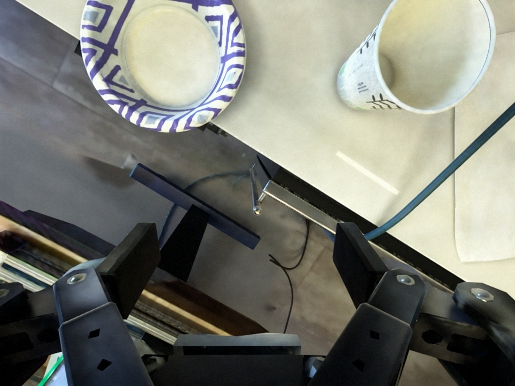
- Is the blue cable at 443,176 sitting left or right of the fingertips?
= right
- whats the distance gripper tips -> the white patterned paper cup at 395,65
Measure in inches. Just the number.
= 10.2
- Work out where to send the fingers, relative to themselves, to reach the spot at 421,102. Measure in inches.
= 5.9 right; 2.3 up; 4.7 forward
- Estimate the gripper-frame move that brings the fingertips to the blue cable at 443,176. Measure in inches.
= 8.0 right; 0.6 down; 5.6 forward
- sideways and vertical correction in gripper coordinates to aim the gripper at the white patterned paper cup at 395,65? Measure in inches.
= 6.0 right; 3.7 up
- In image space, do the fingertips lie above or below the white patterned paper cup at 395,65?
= below
